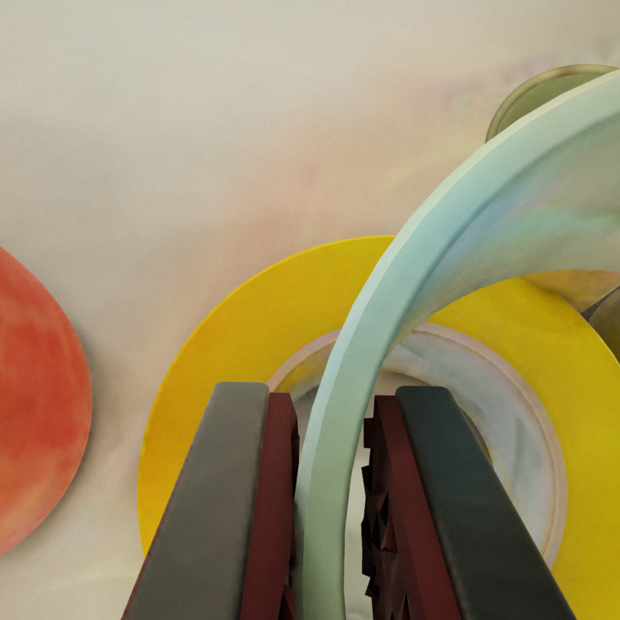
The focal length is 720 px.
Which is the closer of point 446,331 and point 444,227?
point 444,227

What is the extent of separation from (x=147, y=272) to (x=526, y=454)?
143mm

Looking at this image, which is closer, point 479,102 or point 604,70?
point 604,70

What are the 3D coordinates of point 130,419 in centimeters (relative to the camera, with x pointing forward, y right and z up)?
(24.4, -6.1, -3.7)

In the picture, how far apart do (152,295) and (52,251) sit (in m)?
0.040

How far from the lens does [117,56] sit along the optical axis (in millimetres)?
283

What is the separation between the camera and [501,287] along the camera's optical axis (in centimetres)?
19.8

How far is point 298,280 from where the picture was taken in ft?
0.650

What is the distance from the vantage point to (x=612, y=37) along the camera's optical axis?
0.288m

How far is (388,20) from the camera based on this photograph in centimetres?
28.9

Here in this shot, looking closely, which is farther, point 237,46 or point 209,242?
point 237,46

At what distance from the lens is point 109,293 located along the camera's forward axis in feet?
0.842

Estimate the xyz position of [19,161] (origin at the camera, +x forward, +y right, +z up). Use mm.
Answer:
(270, -109, 56)

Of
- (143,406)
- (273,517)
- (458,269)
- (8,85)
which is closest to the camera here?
(273,517)

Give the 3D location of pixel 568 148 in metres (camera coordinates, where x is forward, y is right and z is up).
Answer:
(0.063, 0.023, 0.014)

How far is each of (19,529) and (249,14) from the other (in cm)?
20.8

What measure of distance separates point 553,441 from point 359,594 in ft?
0.282

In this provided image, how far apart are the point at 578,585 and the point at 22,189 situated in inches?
8.87

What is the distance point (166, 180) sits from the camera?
0.269 metres

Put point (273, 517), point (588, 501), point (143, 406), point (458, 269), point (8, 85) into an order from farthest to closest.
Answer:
point (8, 85), point (143, 406), point (588, 501), point (458, 269), point (273, 517)

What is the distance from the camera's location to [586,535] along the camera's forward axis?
0.181m

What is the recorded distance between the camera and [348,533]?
0.771ft
